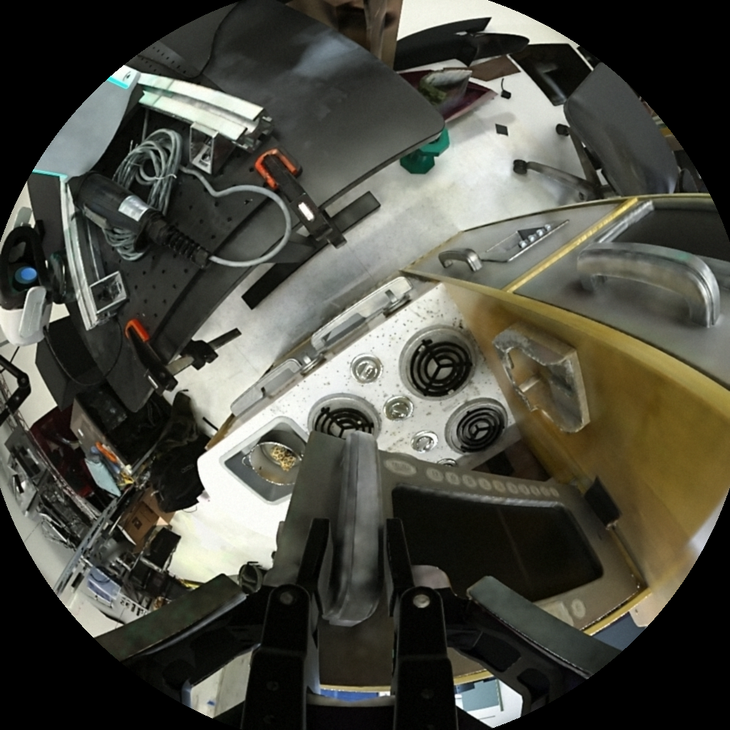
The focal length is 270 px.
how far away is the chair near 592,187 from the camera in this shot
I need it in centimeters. 58.7
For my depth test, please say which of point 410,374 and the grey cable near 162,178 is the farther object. point 410,374
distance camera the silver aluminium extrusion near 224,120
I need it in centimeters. 14.1
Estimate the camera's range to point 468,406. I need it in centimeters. 45.4
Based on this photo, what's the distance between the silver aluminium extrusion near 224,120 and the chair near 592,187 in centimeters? 120.1
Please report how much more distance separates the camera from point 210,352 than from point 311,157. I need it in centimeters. 16.0
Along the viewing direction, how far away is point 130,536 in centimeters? 79.3
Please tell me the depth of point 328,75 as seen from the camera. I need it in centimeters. 16.0
